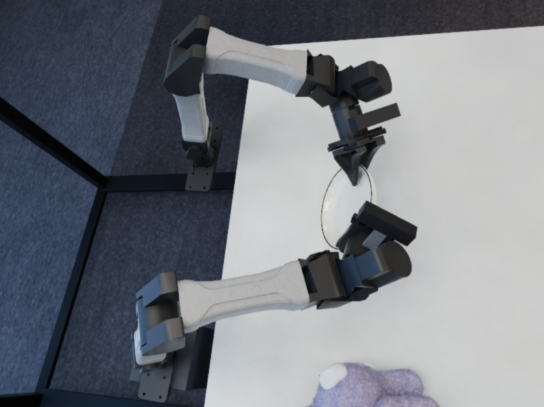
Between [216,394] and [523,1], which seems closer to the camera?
[216,394]

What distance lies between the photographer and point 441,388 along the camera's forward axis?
825mm

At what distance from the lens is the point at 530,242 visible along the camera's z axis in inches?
35.17

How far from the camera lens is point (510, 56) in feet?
3.484

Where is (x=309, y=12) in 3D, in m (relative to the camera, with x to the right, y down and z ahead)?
(0.205, -1.049, 2.251)

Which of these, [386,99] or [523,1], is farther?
[523,1]

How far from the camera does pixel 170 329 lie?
0.532m

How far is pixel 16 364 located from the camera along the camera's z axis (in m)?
1.826

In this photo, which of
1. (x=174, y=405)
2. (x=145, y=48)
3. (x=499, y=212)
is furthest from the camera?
(x=145, y=48)

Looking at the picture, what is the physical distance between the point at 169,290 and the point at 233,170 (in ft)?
4.772

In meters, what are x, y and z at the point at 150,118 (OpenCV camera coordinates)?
(-0.656, -0.460, 2.193)

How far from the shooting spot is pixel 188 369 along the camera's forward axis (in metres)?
0.925

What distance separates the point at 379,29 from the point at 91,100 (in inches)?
64.10

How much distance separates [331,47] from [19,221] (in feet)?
6.025

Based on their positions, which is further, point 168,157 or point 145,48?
point 145,48

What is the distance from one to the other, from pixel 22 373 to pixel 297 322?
5.053 feet

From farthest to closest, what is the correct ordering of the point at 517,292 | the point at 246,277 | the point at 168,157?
the point at 168,157
the point at 517,292
the point at 246,277

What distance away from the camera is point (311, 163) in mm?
1057

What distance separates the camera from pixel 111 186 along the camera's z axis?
1958mm

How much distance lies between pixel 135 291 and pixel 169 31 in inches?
60.09

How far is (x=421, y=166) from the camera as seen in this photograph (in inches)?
39.33

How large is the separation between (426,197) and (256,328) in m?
0.494

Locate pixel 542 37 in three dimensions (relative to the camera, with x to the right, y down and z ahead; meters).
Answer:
(0.689, -0.424, 1.064)
